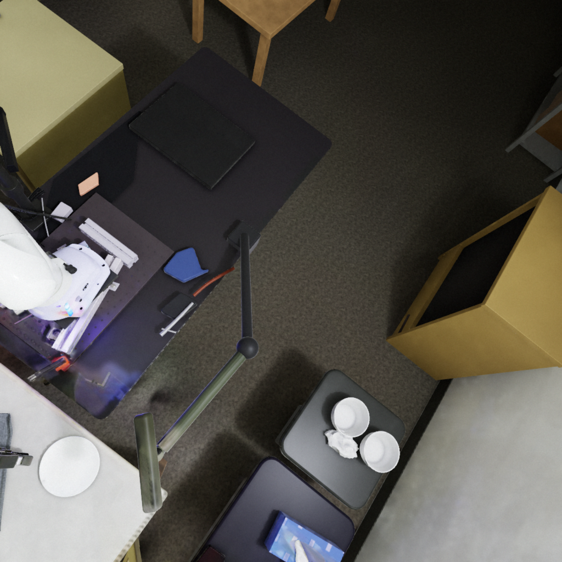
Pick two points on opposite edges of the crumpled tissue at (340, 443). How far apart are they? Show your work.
Actual span ≈ 11.5 cm
Opposite edges: (327, 437), (356, 451)
Apparent span = √((356 − 327)² + (451 − 437)²) = 32 px
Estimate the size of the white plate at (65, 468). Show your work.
Actual span ≈ 13.9 cm
Opposite edges: (49, 447), (88, 486)
Apparent span = √((88 − 49)² + (486 − 447)²) = 55 px
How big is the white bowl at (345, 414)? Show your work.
Actual span ≈ 13.4 cm
Opposite edges: (341, 400), (359, 435)
Apparent span = √((359 − 341)² + (435 − 400)²) = 39 px
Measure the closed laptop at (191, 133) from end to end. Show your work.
Actual span ≈ 34.4 cm
Opposite edges: (152, 104), (233, 165)
Apparent span = √((233 − 152)² + (165 − 104)²) = 101 px
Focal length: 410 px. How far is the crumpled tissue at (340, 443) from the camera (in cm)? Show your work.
Depth = focal length × actual span / apparent span = 410 × 11.5 / 32 = 147.3 cm
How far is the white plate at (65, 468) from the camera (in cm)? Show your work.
Depth = focal length × actual span / apparent span = 410 × 13.9 / 55 = 103.6 cm
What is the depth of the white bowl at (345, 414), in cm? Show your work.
Depth = focal length × actual span / apparent span = 410 × 13.4 / 39 = 140.9 cm
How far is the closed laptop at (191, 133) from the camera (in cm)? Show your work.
Depth = focal length × actual span / apparent span = 410 × 34.4 / 101 = 139.6 cm
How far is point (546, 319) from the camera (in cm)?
143.2
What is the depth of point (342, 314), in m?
2.124
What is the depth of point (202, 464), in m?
1.785
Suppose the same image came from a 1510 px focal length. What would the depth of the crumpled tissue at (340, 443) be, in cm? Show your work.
Depth = focal length × actual span / apparent span = 1510 × 11.5 / 32 = 542.7 cm
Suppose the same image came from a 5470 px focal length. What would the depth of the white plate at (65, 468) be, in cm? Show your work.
Depth = focal length × actual span / apparent span = 5470 × 13.9 / 55 = 1382.4 cm
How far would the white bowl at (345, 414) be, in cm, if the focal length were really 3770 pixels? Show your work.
Depth = focal length × actual span / apparent span = 3770 × 13.4 / 39 = 1295.3 cm
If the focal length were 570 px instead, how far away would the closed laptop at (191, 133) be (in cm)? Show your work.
Depth = focal length × actual span / apparent span = 570 × 34.4 / 101 = 194.1 cm
